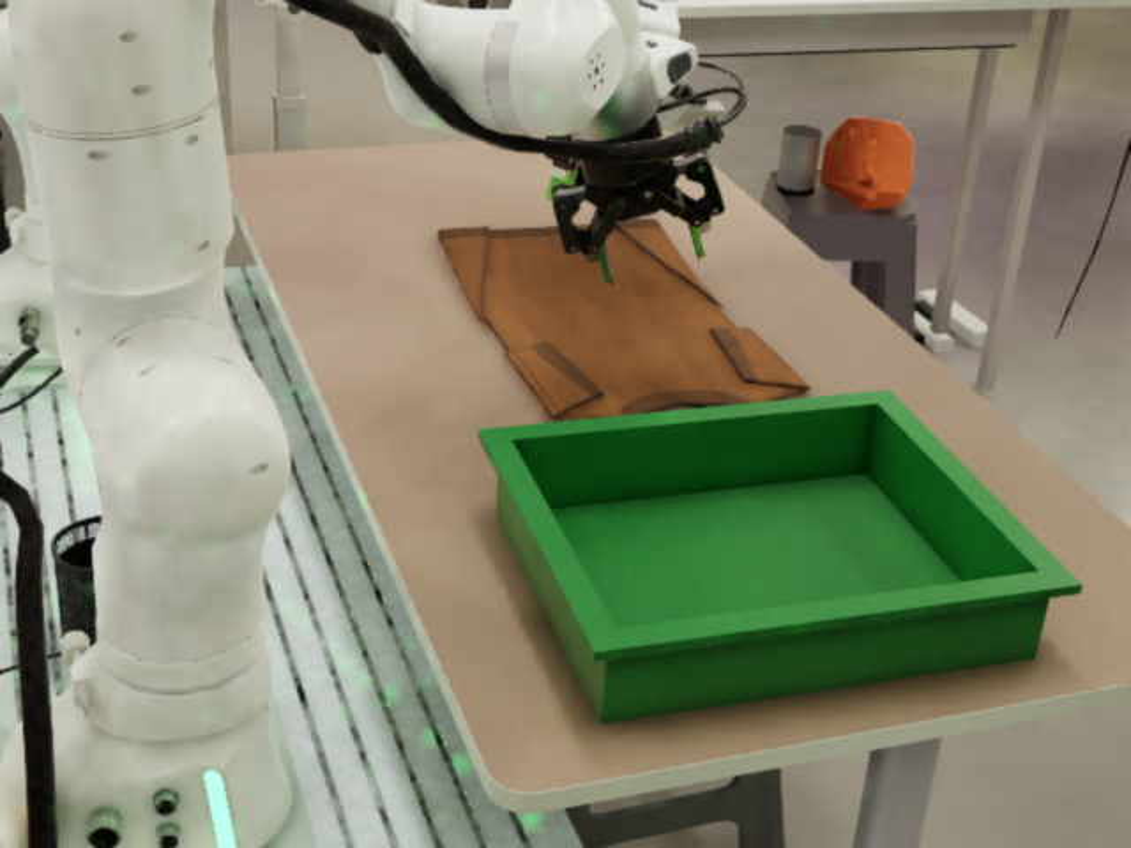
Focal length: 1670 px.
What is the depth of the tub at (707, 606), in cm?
126.8
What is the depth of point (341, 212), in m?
1.913
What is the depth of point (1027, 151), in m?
3.325
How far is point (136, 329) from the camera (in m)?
1.025
